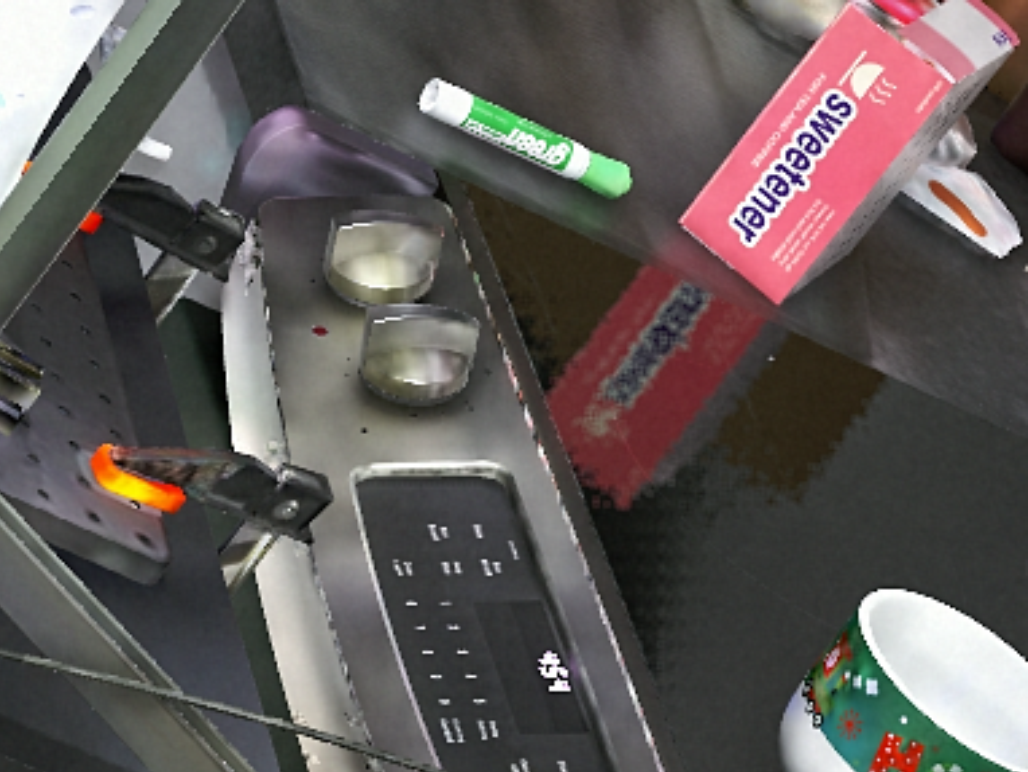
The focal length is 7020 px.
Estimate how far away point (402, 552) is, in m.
3.145
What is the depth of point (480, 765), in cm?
302.4
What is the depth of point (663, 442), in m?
3.301
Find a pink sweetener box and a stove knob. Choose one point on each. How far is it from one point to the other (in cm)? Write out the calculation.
Pink sweetener box: pixel (884, 68), depth ~ 347.5 cm
Stove knob: pixel (431, 340), depth ~ 323.0 cm
Difference in the image plane ~ 27.9 cm
Depth difference = 347.5 - 323.0 = 24.5 cm
Straight-line distance = sqrt(difference in the image plane**2 + depth difference**2) = sqrt(27.9**2 + 24.5**2) = 37.1 cm
